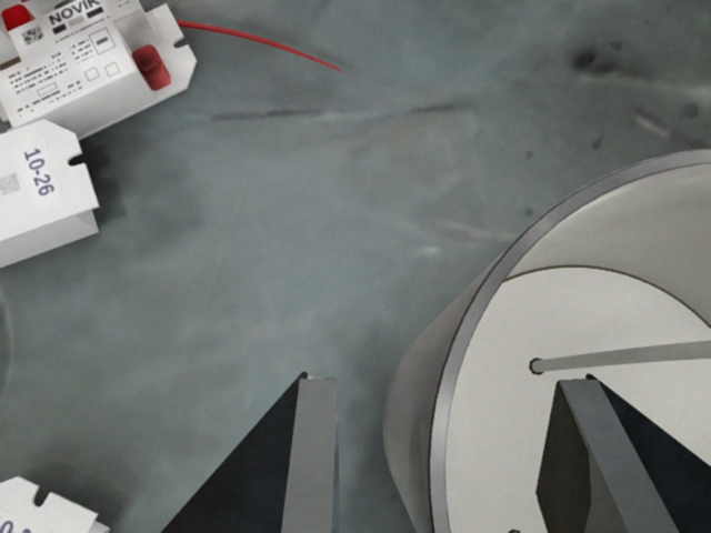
The camera sees the spot at 613,277 at a depth of 18 cm.
The z-distance from the camera to the driver seen at 92,61 is 26 cm.
From where the picture was taken, the spot at 42,522 is about 22 cm away.
In this image, the spot at 137,40 is behind the spot at 586,310 by roughly 10 cm.
Looking at the spot at 53,217 and the spot at 246,484, the one further back is the spot at 53,217.
